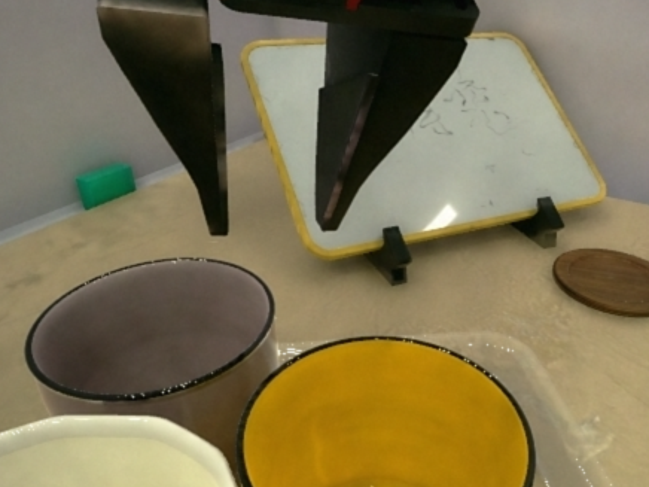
The small green block at [107, 180] appears at a camera distance of 527 mm.
As the crow flies, the small green block at [107, 180] to the whiteboard stand at [395, 261] is 309 mm.
The estimated distance from point [235, 344] to point [173, 419] is 84 mm.
